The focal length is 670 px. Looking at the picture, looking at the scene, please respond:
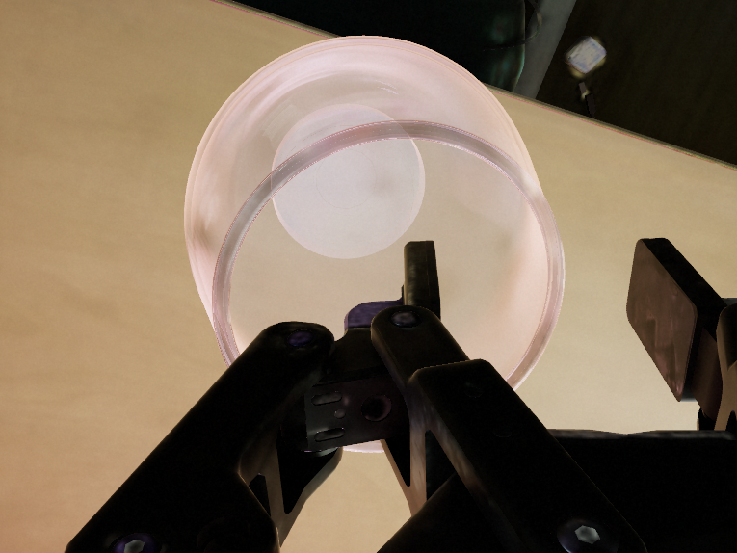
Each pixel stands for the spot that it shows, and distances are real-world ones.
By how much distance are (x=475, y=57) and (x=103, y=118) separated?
2.389 feet

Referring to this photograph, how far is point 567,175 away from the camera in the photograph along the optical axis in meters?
0.248

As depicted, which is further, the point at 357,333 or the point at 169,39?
the point at 169,39

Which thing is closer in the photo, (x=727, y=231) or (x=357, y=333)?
(x=357, y=333)

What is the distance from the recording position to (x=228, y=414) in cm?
9.7

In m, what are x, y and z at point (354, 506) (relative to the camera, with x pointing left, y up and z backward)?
(0.006, -0.102, -0.298)

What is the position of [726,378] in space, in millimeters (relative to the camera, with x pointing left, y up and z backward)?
(-55, -16, -103)

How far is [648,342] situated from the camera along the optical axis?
15.1 centimetres

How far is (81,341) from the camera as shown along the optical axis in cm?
24.7

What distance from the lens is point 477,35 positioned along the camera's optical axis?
855 millimetres

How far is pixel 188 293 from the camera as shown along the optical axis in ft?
0.805

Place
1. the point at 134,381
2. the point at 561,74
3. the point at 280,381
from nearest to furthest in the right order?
the point at 280,381
the point at 134,381
the point at 561,74

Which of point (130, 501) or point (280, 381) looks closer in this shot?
point (130, 501)

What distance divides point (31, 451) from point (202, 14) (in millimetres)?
178

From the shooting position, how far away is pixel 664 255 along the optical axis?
14.7 centimetres

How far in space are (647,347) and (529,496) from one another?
0.306ft

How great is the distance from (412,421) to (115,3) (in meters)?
0.169

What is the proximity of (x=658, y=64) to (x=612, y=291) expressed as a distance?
0.892 m

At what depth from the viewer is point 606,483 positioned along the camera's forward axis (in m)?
0.086

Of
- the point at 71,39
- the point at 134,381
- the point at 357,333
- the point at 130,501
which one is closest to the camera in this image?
the point at 130,501

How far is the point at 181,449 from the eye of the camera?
0.090 meters

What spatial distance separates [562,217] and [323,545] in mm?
179

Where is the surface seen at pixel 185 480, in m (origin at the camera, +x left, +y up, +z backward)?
(0.023, -0.026, -0.085)
